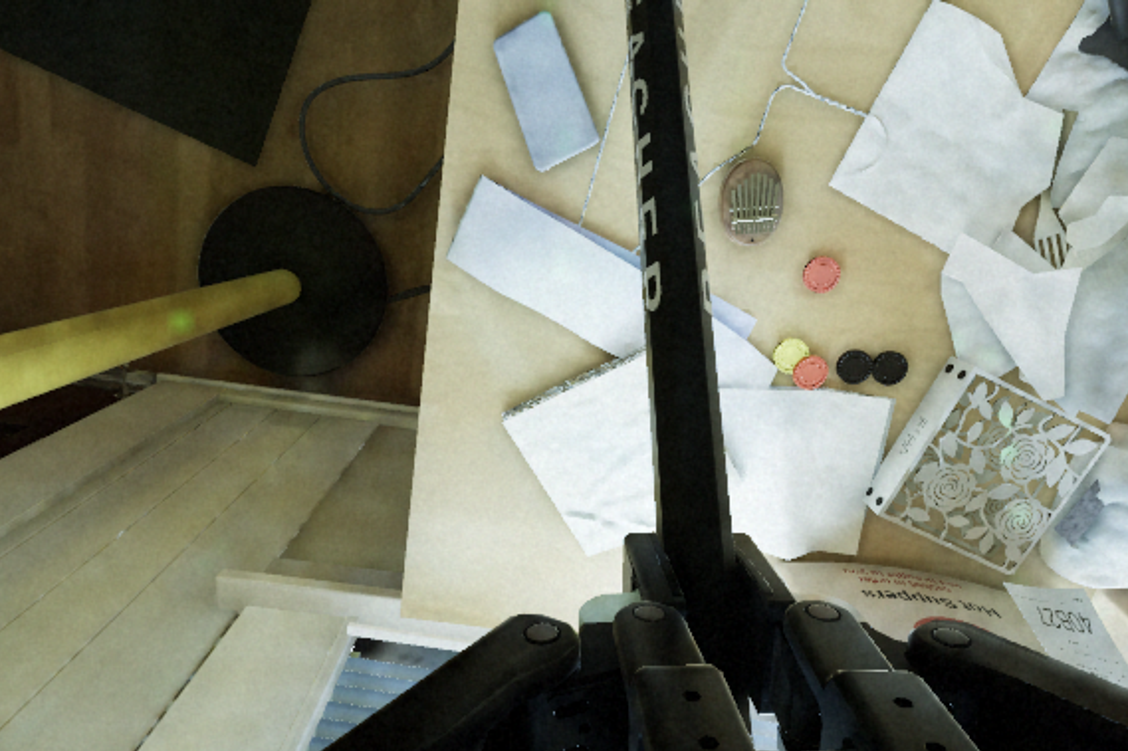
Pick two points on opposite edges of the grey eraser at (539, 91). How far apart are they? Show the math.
Actual span ~ 5.6 cm
Endpoints: (511, 102), (576, 78)
Span in the image = sqrt((576 - 511)**2 + (102 - 78)**2) = 69 px
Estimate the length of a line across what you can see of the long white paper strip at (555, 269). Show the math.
Actual span ~ 7.4 cm
Endpoints: (532, 308), (577, 234)
Span in the image = sqrt((577 - 532)**2 + (308 - 234)**2) = 87 px
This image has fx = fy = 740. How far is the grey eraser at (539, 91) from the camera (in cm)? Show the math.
Distance = focal length * actual span / span in the image = 740 * 5.6 / 69 = 60.1 cm
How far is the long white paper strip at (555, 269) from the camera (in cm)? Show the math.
Distance = focal length * actual span / span in the image = 740 * 7.4 / 87 = 62.9 cm
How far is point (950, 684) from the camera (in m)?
0.112
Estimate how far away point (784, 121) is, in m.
0.620
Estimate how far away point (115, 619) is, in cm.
74.5
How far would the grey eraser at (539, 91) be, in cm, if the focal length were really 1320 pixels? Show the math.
Distance = focal length * actual span / span in the image = 1320 * 5.6 / 69 = 107.1 cm
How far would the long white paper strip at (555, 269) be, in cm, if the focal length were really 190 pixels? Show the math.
Distance = focal length * actual span / span in the image = 190 * 7.4 / 87 = 16.2 cm
